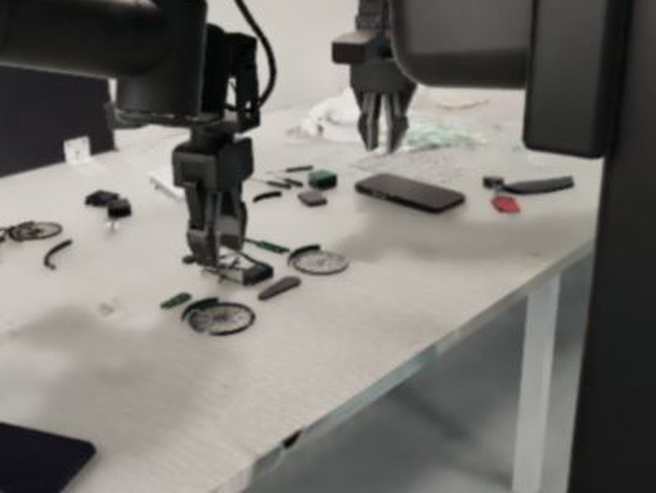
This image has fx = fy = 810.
1. The black phone at pixel column 431, row 202 is how far from the camera in mm? Don't use digits.
One thousand one hundred fifteen millimetres.
2. Guess how far the point at column 277, row 10 is from the lens. (Unit: mm) Don't use digits.
One thousand six hundred fifty-one millimetres.
3. The point at column 632, row 40 and the point at column 61, row 362: which one is nearer to the camera?
The point at column 632, row 40.
4. Can you estimate how far the point at column 632, row 40 is from the black phone at pixel column 431, row 202 in mm? Don't use digits.
Five hundred eighty-five millimetres.
